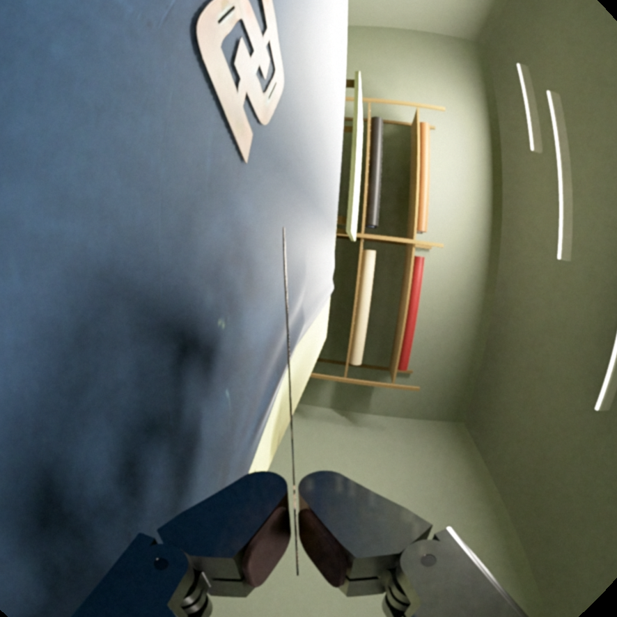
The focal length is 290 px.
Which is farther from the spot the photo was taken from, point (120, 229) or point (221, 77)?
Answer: point (221, 77)
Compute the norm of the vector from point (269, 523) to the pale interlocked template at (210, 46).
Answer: roughly 0.206 m
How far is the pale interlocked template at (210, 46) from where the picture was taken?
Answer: roughly 0.097 m
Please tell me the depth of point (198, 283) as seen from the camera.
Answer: roughly 0.142 m
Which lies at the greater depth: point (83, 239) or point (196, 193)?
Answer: point (196, 193)
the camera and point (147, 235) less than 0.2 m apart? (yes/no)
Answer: yes
